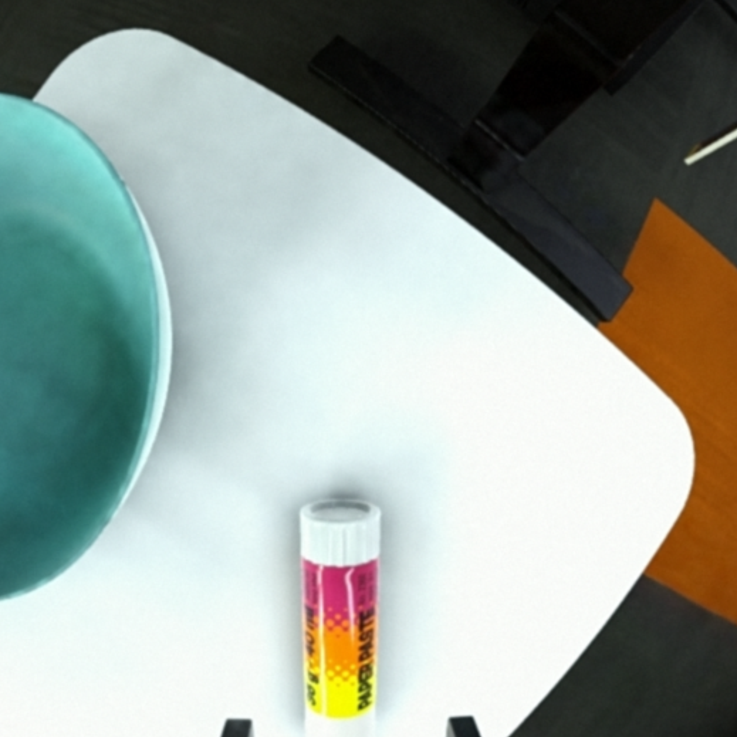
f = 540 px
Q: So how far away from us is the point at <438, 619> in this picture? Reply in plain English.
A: 21.3 centimeters.
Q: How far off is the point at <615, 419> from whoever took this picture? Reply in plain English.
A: Its depth is about 21.7 centimeters.
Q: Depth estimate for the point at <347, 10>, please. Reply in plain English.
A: Roughly 81.9 centimeters.
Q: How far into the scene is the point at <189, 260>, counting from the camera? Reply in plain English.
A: Somewhere near 20.1 centimeters.
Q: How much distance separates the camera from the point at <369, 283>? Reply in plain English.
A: Roughly 20.7 centimeters from the viewpoint.
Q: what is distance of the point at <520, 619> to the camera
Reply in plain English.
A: It's roughly 21.7 centimeters from the lens.
